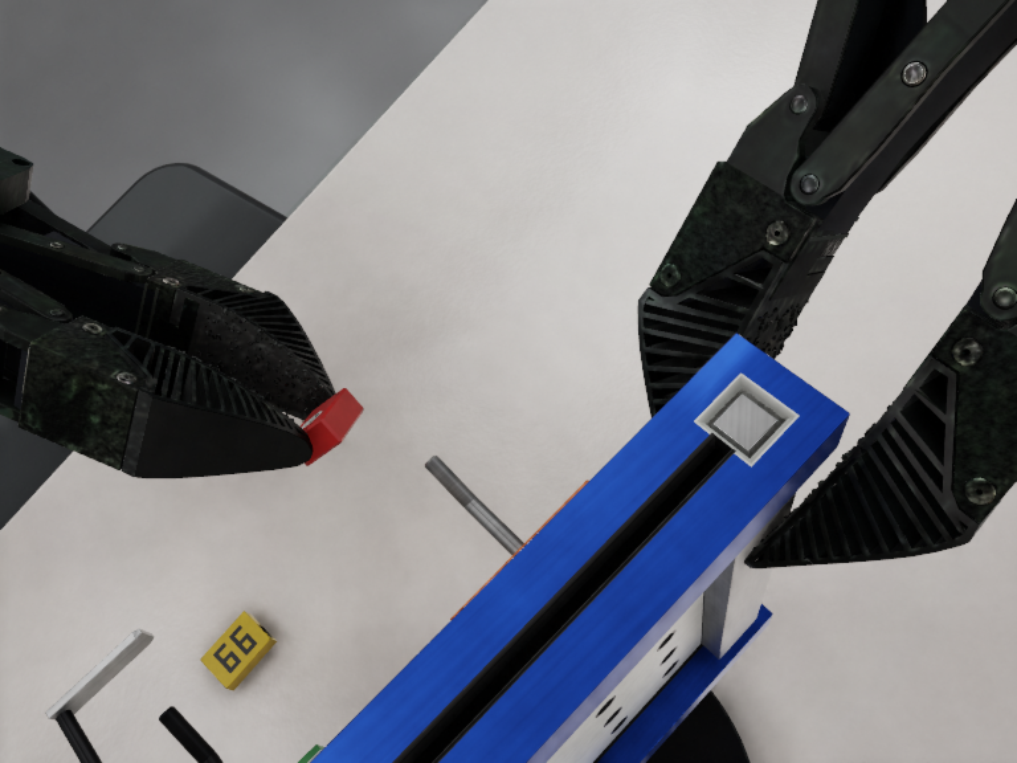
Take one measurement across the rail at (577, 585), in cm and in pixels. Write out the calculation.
Real size ≈ 2.8 cm
Edges: (531, 539), (646, 653)
Size in pixels = √((646 − 531)² + (653 − 539)²) = 162 px
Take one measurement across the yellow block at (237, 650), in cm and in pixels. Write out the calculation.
Real size ≈ 2.1 cm
Edges: (221, 636), (254, 666)
Size in pixels = √((254 − 221)² + (666 − 636)²) = 45 px
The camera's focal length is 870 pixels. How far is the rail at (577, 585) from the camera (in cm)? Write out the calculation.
Depth = focal length × real size / size in pixels = 870 × 2.8 / 162 = 15.0 cm
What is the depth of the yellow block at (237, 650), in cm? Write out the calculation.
Depth = focal length × real size / size in pixels = 870 × 2.1 / 45 = 40.6 cm
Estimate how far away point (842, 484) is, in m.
0.175
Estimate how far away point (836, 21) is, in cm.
16.5
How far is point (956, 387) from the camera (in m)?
0.158
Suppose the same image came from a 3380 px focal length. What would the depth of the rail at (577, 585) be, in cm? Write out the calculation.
Depth = focal length × real size / size in pixels = 3380 × 2.8 / 162 = 58.4 cm
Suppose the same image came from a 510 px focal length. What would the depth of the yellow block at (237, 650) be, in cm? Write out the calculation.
Depth = focal length × real size / size in pixels = 510 × 2.1 / 45 = 23.8 cm
